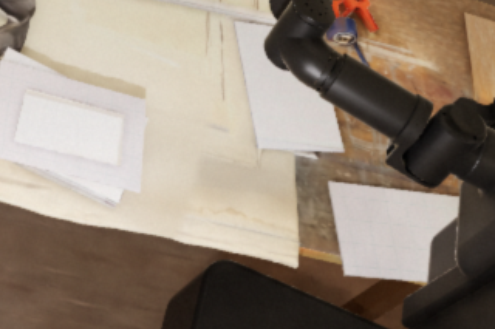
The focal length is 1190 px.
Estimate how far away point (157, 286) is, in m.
2.975
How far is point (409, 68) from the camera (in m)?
2.705
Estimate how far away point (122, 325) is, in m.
2.880
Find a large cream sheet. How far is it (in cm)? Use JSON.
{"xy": [201, 132], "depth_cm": 236.7}
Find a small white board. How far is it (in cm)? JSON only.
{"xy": [45, 125], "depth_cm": 216.6}
